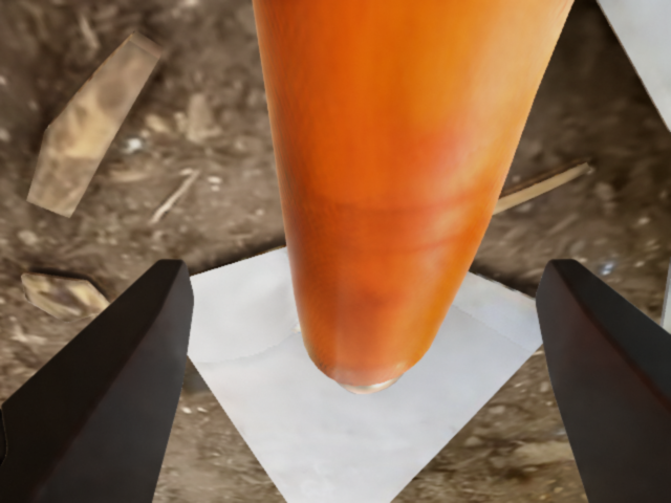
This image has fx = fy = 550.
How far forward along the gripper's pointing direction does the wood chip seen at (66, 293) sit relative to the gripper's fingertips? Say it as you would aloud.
Fifty millimetres
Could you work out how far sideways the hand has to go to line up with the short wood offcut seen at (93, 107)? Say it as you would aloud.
Fifty-nine millimetres to the left
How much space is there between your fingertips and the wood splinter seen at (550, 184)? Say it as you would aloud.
Seventy-one millimetres
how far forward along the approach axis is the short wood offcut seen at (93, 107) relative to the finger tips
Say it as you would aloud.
Forty-five millimetres
